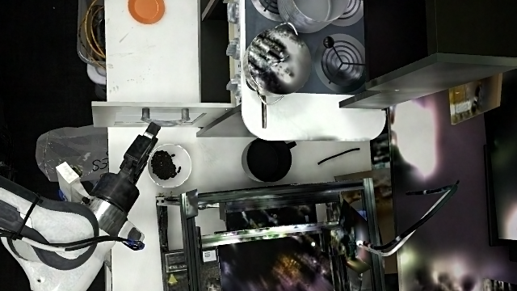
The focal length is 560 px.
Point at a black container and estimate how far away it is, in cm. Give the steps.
Pixel: (278, 163)
Opposite edges: (241, 157), (291, 163)
Span in pixels = √((291 - 241)² + (163 - 157)²) = 50 px
Physical span ≈ 13.6 cm
Depth = focal length · physical span / span in pixels = 560 · 13.6 / 50 = 152.3 cm
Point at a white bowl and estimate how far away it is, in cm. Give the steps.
Pixel: (181, 158)
Opposite edges: (169, 143), (169, 188)
Span in pixels = 188 - 143 = 45 px
Physical span ≈ 11.6 cm
Depth = focal length · physical span / span in pixels = 560 · 11.6 / 45 = 144.4 cm
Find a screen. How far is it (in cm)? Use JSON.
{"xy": [512, 248], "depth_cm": 118.3}
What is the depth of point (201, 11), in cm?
147.7
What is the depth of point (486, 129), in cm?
121.7
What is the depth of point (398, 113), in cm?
116.5
